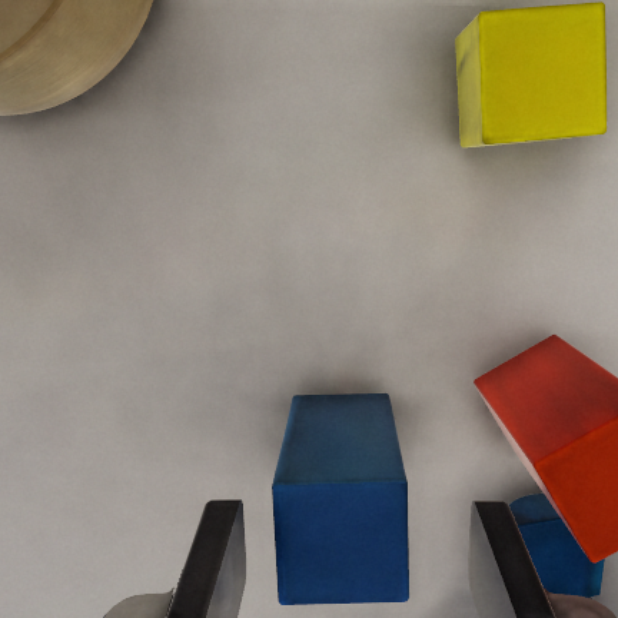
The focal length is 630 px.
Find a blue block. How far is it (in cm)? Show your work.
Location: (341, 478)
Edge pixels: (273, 500), (407, 497)
Size in the image = √((407 − 273)² + (500 − 497)²) = 134 px
Actual size ≈ 2.9 cm
Depth = focal length × actual size / size in the image = 630 × 2.9 / 134 = 13.6 cm
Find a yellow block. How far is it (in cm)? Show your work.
Location: (551, 86)
Edge pixels: (457, 80), (606, 69)
Size in the image = √((606 − 457)² + (80 − 69)²) = 149 px
Actual size ≈ 3.8 cm
Depth = focal length × actual size / size in the image = 630 × 3.8 / 149 = 16.1 cm
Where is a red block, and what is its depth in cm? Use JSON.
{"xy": [570, 418], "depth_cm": 14.7}
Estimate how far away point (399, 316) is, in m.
0.191
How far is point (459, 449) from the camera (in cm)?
20.0
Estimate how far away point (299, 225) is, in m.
0.185
